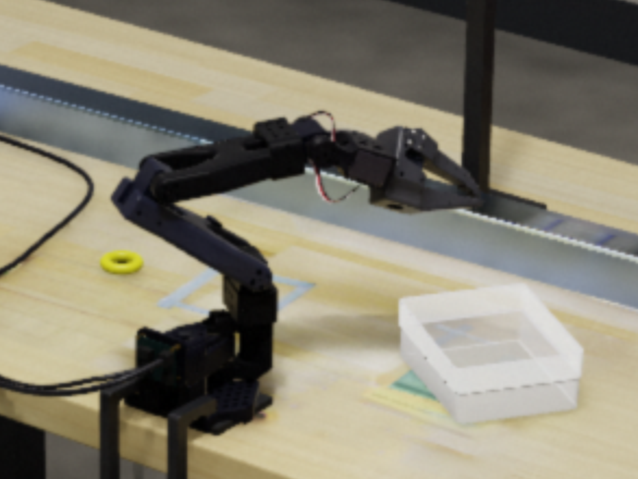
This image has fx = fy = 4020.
Q: Measure how far the spot at column 170, row 238 and the translucent plastic bin near column 454, row 349 are from each other. Use a full sentence.
A: The Euclidean distance from the spot at column 170, row 238 to the translucent plastic bin near column 454, row 349 measures 1.1 feet.
Q: So how far away from us is the spot at column 170, row 238 in this picture? Use a full sentence.
A: The z-distance from the camera to the spot at column 170, row 238 is 10.9 feet.
Q: In this picture, how far from the camera is the translucent plastic bin near column 454, row 349? Use a full sentence.
A: Judging by eye, the translucent plastic bin near column 454, row 349 is 11.5 feet from the camera.
Q: Let me know the depth of the spot at column 443, row 207. Use a full sentence.
A: The depth of the spot at column 443, row 207 is 11.1 feet.
Q: how far away is the spot at column 621, row 453 from the spot at column 40, row 57
Use a full sentence.
A: Measured point to point, the spot at column 40, row 57 and the spot at column 621, row 453 are 3.4 feet apart.
Q: Distance of the spot at column 353, row 160 from the lens? Use a full sentence.
A: From where the picture was taken, the spot at column 353, row 160 is about 10.9 feet away.
